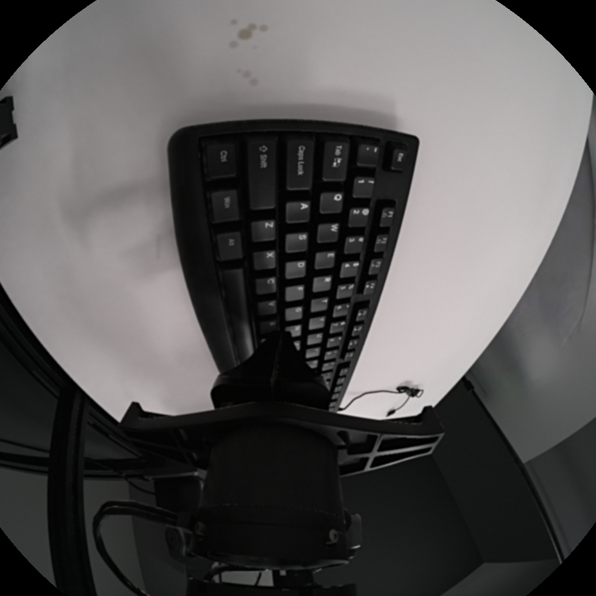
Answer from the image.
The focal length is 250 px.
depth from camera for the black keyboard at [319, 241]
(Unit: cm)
14.7 centimetres
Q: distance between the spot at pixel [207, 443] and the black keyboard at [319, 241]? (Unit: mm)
124 millimetres
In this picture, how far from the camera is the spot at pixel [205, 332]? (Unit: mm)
183 millimetres
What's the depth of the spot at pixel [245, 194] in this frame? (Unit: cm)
12.0 centimetres
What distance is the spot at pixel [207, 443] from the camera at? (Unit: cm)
9.6 centimetres
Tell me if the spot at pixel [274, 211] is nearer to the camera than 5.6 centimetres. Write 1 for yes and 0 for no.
0
